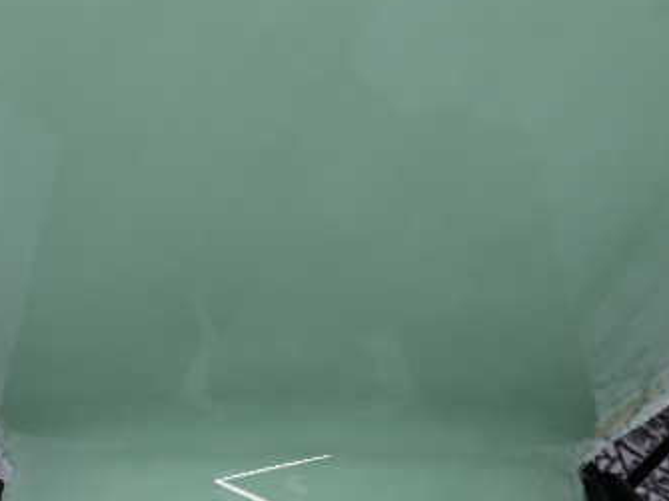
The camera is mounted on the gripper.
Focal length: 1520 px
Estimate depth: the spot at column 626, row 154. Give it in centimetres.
9.1
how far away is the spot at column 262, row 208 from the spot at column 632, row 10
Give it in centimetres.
2.4
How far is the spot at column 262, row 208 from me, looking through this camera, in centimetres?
8.8
